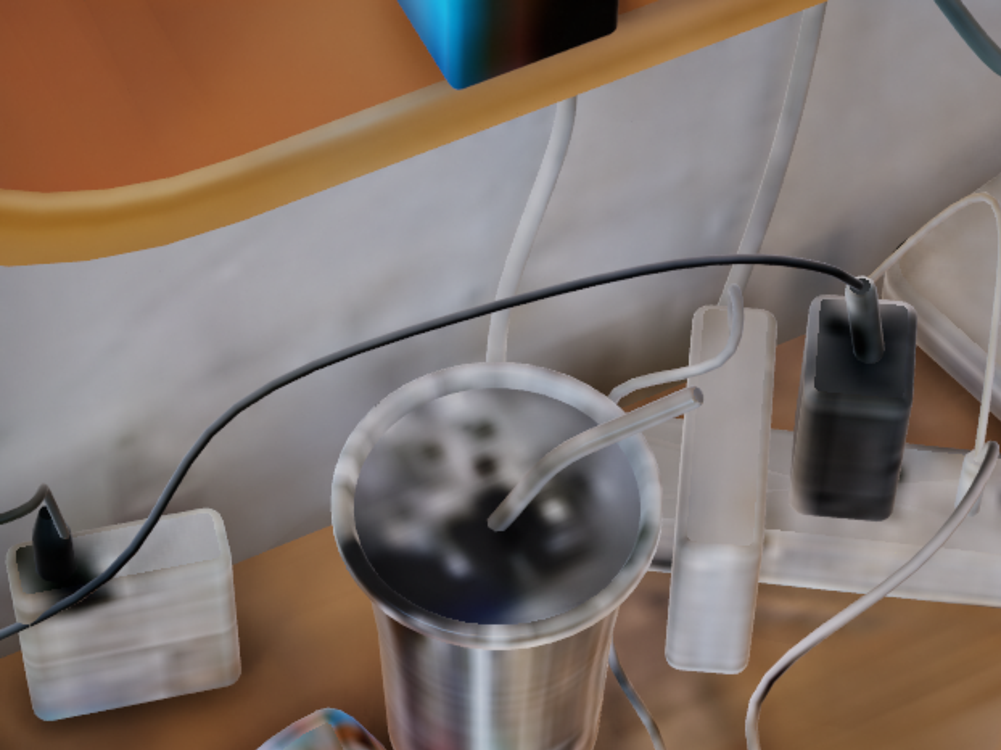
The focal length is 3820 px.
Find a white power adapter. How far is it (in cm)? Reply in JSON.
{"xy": [720, 533], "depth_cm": 105.6}
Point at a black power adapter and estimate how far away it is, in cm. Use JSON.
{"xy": [855, 404], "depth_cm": 108.8}
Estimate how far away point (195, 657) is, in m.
1.11
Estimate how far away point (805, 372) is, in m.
1.09
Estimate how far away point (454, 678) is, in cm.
104.0
